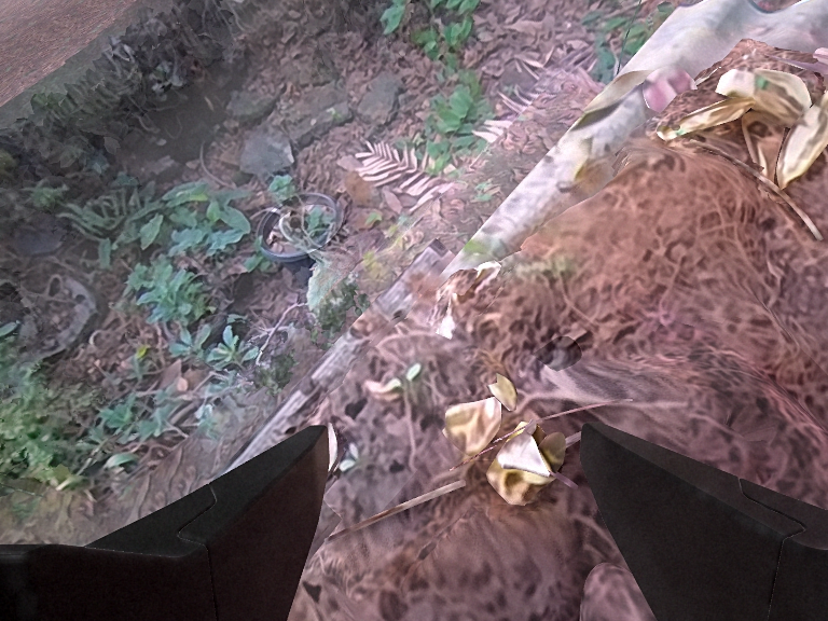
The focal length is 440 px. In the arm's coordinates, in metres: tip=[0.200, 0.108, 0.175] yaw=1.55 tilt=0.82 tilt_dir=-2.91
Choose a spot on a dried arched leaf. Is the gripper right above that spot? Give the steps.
Dried arched leaf: at (453, 315)
Spot straight below the gripper: (503, 518)
Gap right in the image ≈ -0.020 m
Gap up in the image ≈ 0.127 m
Image right, in the arm's axes = (cos(yaw), sin(yaw)) = (cos(1.55), sin(1.55)) = (0.021, 1.000)
Image up, in the arm's axes = (-sin(yaw), cos(yaw)) = (-1.000, 0.021)
Move = gap right × image right + gap up × image up = -0.020 × (0.021, 1.000) + 0.127 × (-1.000, 0.021) = (-0.127, -0.017) m
Target = tip + move = (0.200, 0.108) + (-0.127, -0.017) = (0.073, 0.091) m
Length of the move = √((-0.127)² + (-0.017)²) = 0.128 m
Lined up (within 0.02 m)? 0.128 ≥ 0.02, so no
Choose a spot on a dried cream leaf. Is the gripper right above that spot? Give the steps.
Dried cream leaf: at (466, 430)
Spot straight below the gripper: (503, 518)
Gap right in the image ≈ -0.016 m
Gap up in the image ≈ 0.047 m
Image right, in the arm's axes = (cos(yaw), sin(yaw)) = (cos(1.55), sin(1.55)) = (0.021, 1.000)
Image up, in the arm's axes = (-sin(yaw), cos(yaw)) = (-1.000, 0.021)
Move = gap right × image right + gap up × image up = -0.016 × (0.021, 1.000) + 0.047 × (-1.000, 0.021) = (-0.047, -0.015) m
Target = tip + move = (0.200, 0.108) + (-0.047, -0.015) = (0.153, 0.093) m
Length of the move = √((-0.047)² + (-0.015)²) = 0.049 m
Lined up (within 0.02 m)? 0.049 ≥ 0.02, so no
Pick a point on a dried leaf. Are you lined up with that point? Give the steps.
Dried leaf: at (507, 399)
Spot straight below the gripper: (503, 518)
Gap right in the image ≈ 0.009 m
Gap up in the image ≈ 0.062 m
Image right, in the arm's axes = (cos(yaw), sin(yaw)) = (cos(1.55), sin(1.55)) = (0.021, 1.000)
Image up, in the arm's axes = (-sin(yaw), cos(yaw)) = (-1.000, 0.021)
Move = gap right × image right + gap up × image up = 0.009 × (0.021, 1.000) + 0.062 × (-1.000, 0.021) = (-0.062, 0.010) m
Target = tip + move = (0.200, 0.108) + (-0.062, 0.010) = (0.138, 0.118) m
Length of the move = √((-0.062)² + 0.010²) = 0.063 m
Lined up (within 0.02 m)? 0.063 ≥ 0.02, so no
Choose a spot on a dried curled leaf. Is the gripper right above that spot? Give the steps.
Dried curled leaf: at (789, 94)
Spot straight below the gripper: (503, 518)
Gap right in the image ≈ 0.235 m
Gap up in the image ≈ 0.272 m
Image right, in the arm's axes = (cos(yaw), sin(yaw)) = (cos(1.55), sin(1.55)) = (0.021, 1.000)
Image up, in the arm's axes = (-sin(yaw), cos(yaw)) = (-1.000, 0.021)
Move = gap right × image right + gap up × image up = 0.235 × (0.021, 1.000) + 0.272 × (-1.000, 0.021) = (-0.267, 0.241) m
Target = tip + move = (0.200, 0.108) + (-0.267, 0.241) = (-0.067, 0.349) m
Length of the move = √((-0.267)² + 0.241²) = 0.360 m
Lined up (within 0.02 m)? 0.360 ≥ 0.02, so no
